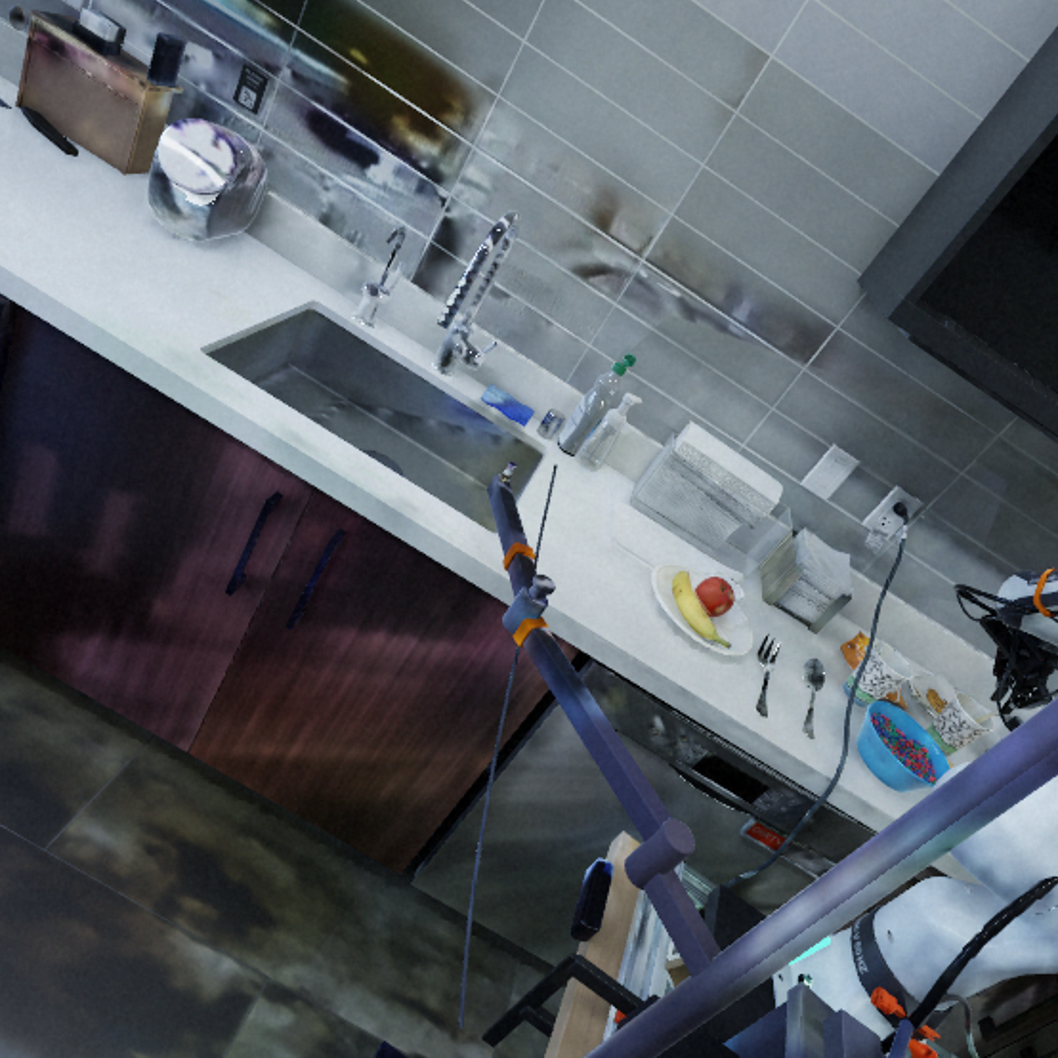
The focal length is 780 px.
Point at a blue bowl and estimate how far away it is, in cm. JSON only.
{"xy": [881, 768], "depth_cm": 133.2}
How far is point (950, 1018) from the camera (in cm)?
148.8
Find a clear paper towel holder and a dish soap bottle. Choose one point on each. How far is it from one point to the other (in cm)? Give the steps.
Clear paper towel holder: pixel (751, 529), depth ≈ 162.8 cm
Dish soap bottle: pixel (573, 432), depth ≈ 164.0 cm
Offset in the image plane ≈ 42.4 cm
Depth offset = 164.0 - 162.8 = 1.2 cm
Total distance = sqrt(offset in the image plane^2 + depth offset^2) = sqrt(42.4^2 + 1.2^2) = 42.4 cm
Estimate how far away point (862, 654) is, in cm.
159.3
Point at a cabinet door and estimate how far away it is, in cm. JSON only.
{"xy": [170, 541], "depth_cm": 133.2}
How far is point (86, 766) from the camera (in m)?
1.534
